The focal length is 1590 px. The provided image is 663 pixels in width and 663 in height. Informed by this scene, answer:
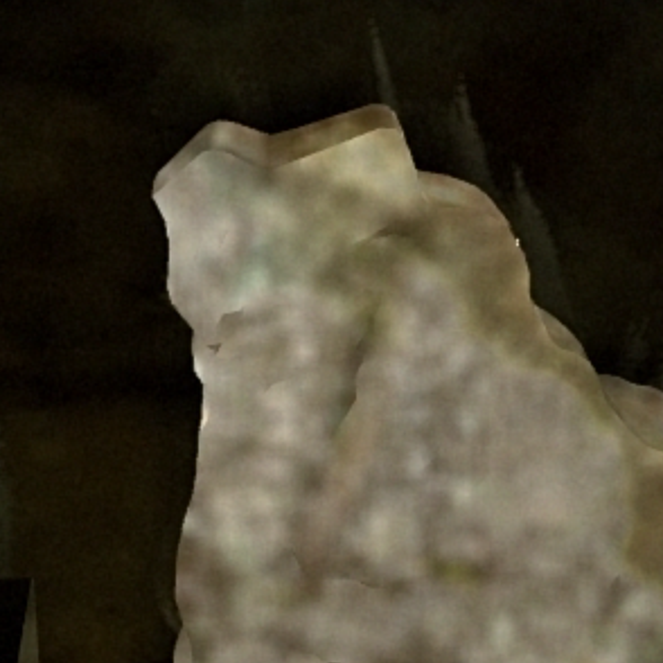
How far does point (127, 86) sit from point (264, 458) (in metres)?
0.04

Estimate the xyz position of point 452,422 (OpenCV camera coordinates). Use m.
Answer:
(0.010, 0.008, 0.136)

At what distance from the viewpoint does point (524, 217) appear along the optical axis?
0.15m

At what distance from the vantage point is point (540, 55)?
0.474ft

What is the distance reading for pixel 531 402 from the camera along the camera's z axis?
0.460 ft

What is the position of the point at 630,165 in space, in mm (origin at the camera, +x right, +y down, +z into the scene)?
(27, -15, 152)

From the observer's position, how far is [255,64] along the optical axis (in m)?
0.14

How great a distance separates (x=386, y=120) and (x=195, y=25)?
19 mm

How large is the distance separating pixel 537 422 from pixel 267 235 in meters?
0.03

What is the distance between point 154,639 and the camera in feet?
0.60

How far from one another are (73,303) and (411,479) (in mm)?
39

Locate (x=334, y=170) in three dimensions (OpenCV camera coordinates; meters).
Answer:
(0.000, -0.013, 0.133)

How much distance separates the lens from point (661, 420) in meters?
0.15

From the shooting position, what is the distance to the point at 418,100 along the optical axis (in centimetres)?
14.6

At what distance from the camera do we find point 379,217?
0.438 ft

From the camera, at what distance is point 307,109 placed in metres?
0.14
